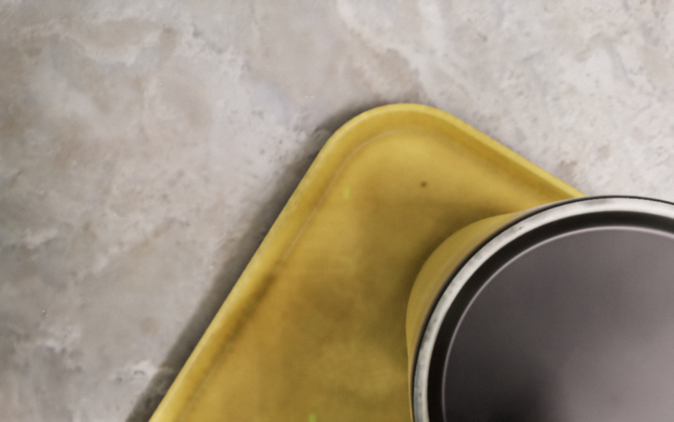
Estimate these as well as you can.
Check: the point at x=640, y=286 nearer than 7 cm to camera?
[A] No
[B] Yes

A

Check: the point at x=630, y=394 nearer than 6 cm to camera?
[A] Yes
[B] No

B

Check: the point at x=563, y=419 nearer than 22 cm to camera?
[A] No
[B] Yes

B

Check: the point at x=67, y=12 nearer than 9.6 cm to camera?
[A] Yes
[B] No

B

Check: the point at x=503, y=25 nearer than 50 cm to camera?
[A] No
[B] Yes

B

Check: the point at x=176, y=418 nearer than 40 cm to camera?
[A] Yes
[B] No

A

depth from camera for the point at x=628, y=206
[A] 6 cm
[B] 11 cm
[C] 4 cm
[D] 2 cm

B

